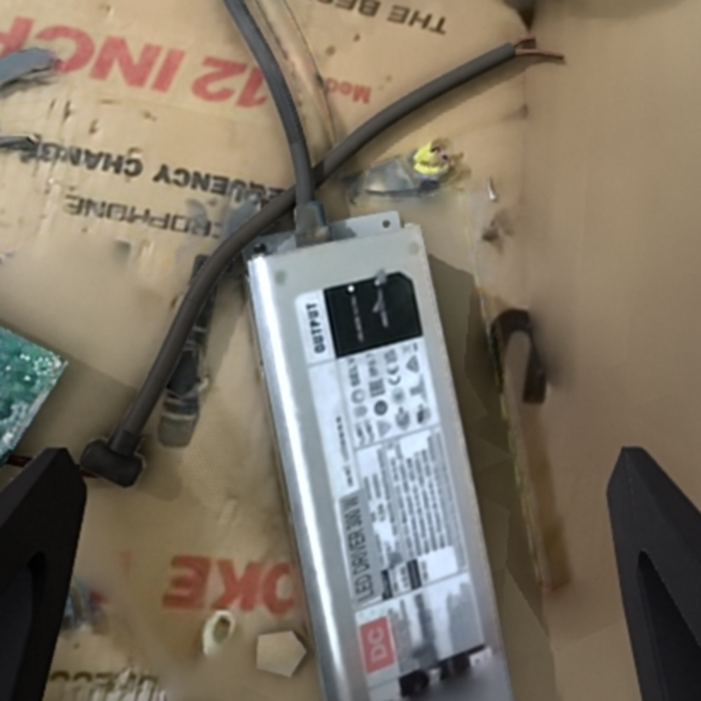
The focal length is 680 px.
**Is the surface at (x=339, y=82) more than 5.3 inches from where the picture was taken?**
Yep.

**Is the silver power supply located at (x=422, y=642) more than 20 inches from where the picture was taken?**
Nope.

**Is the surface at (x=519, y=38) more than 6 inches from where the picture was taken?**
Yep.

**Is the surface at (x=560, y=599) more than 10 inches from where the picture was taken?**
Yep.

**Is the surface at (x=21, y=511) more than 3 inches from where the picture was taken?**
Yep.

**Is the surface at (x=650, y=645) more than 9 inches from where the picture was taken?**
Nope.

